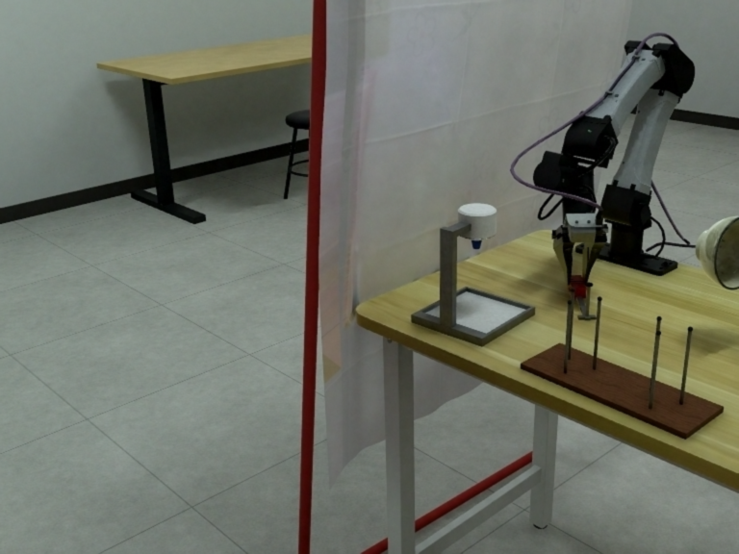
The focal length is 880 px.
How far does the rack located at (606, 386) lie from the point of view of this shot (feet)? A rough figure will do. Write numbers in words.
four feet

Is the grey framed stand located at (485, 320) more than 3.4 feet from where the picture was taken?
yes

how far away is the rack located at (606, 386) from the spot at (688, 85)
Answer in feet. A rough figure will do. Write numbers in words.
two feet

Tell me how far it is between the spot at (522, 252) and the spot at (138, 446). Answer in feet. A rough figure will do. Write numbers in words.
four feet

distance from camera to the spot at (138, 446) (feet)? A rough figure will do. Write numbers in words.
eight feet

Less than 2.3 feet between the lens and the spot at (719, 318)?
no

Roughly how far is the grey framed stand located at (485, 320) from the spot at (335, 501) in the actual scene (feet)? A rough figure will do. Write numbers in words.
three feet

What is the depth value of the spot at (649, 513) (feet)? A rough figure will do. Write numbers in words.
seven feet

